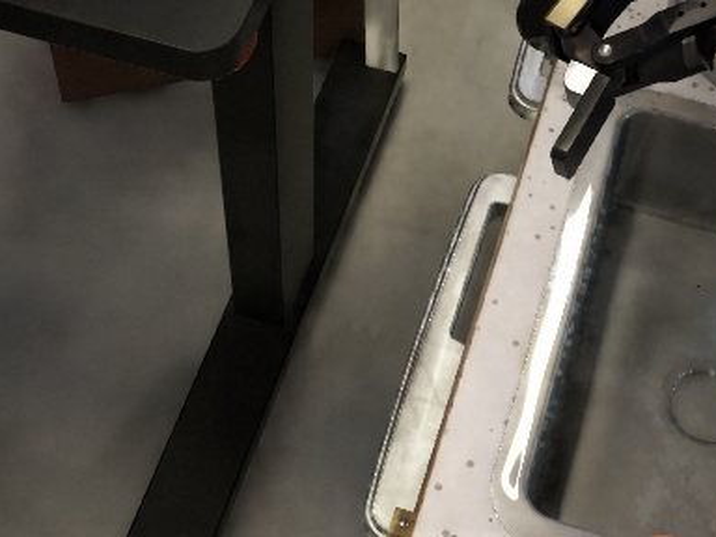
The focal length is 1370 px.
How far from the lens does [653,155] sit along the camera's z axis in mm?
698

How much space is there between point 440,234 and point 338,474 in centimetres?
26.7

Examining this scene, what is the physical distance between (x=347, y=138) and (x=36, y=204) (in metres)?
0.304

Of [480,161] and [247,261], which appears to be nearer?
[247,261]

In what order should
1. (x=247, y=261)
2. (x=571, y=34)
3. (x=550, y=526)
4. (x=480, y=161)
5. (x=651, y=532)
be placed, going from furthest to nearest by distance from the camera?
(x=480, y=161) → (x=247, y=261) → (x=651, y=532) → (x=550, y=526) → (x=571, y=34)

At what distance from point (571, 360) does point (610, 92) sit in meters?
0.202

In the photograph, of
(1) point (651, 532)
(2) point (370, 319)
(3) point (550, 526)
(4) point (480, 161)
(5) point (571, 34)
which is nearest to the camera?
(5) point (571, 34)

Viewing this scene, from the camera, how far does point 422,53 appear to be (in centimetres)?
142.5

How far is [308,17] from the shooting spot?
960 mm

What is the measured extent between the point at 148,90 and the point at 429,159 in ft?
0.966

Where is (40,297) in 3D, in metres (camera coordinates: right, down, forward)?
(-0.292, 0.026, 1.252)

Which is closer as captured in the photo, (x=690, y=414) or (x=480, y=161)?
(x=690, y=414)

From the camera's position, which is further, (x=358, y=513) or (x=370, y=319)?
(x=370, y=319)

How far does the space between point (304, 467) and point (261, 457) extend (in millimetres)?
38

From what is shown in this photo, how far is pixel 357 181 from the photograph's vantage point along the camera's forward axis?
1290mm

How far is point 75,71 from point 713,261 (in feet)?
2.610

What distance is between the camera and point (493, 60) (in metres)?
1.424

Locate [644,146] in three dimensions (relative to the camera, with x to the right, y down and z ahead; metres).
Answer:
(0.145, -0.062, 0.695)

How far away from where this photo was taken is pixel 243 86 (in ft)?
3.041

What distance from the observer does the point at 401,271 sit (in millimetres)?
1283

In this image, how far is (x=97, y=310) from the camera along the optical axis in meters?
1.248

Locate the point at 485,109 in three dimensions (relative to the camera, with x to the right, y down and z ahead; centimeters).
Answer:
(13.0, -16.2, 139.0)

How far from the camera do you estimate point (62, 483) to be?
115.8 cm
